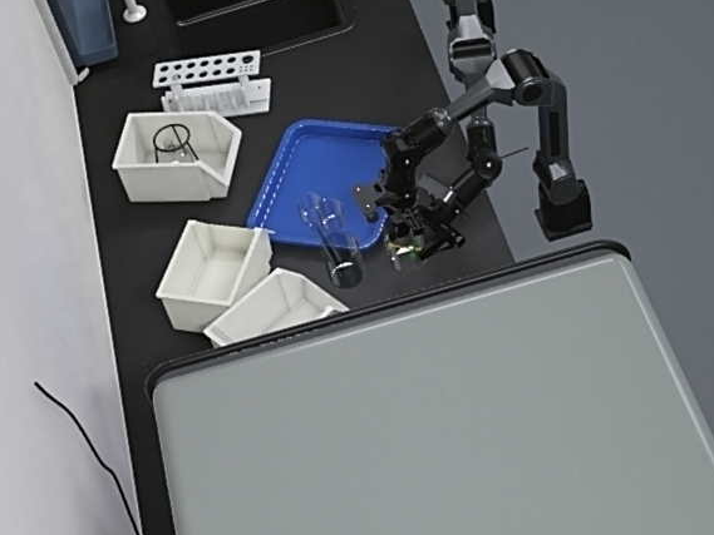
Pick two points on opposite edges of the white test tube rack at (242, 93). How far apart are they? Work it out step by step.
True size ≈ 24.1 cm
Edge pixels: (165, 93), (269, 80)
Apparent size = sqrt((269 - 165)^2 + (93 - 80)^2) = 105 px
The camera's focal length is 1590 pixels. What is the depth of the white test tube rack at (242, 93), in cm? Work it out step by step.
Distance = focal length * true size / apparent size = 1590 * 24.1 / 105 = 364.9 cm
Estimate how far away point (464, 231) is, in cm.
314.7
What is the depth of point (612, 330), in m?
2.233
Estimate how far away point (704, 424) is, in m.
2.113
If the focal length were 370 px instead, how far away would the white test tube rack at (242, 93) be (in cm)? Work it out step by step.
Distance = focal length * true size / apparent size = 370 * 24.1 / 105 = 84.9 cm
